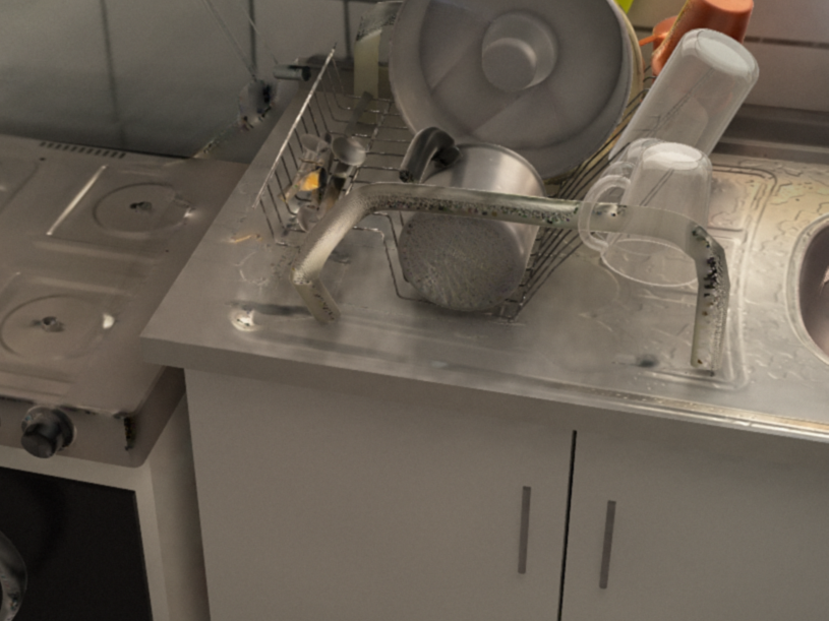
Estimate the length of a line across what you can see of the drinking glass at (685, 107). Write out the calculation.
Physical span ≈ 7.9 cm
Edges: (651, 86), (724, 131)
Span in pixels = √((724 − 651)² + (131 − 86)²) = 86 px
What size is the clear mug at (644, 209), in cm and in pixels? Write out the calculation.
Physical span ≈ 11.7 cm
Edges: (632, 279), (657, 142)
Span in pixels = √((657 − 632)² + (279 − 142)²) = 139 px
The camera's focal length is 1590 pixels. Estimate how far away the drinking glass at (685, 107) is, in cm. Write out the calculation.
Distance from the camera = focal length × physical span ÷ span in pixels = 1590 × 7.9 ÷ 86 = 146.1 cm
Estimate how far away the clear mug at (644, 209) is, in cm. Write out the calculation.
Distance from the camera = focal length × physical span ÷ span in pixels = 1590 × 11.7 ÷ 139 = 133.8 cm
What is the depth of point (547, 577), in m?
1.57
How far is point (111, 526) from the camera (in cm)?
168.0
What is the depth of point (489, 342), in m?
1.47
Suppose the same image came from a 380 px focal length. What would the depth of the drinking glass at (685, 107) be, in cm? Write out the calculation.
Distance from the camera = focal length × physical span ÷ span in pixels = 380 × 7.9 ÷ 86 = 34.9 cm
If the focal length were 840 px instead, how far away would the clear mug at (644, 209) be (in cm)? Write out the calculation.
Distance from the camera = focal length × physical span ÷ span in pixels = 840 × 11.7 ÷ 139 = 70.7 cm
